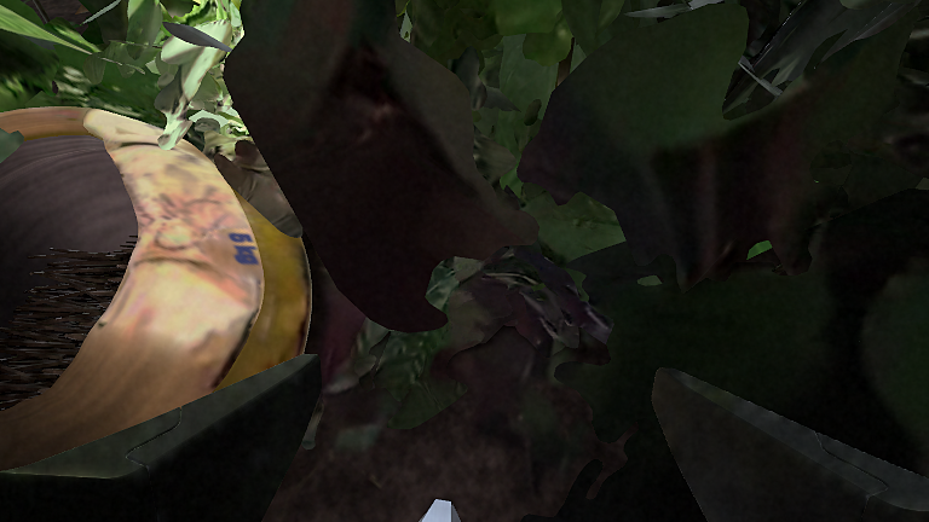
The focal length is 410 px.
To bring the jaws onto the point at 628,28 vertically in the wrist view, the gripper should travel 11.9cm up.
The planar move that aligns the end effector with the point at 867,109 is 14.4cm right and 7.2cm up.
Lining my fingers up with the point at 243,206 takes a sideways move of 25.6cm left.
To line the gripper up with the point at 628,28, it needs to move 7.7cm right.
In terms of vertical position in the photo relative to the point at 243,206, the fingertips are further down.
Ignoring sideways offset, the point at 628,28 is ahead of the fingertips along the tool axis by 14.4cm.
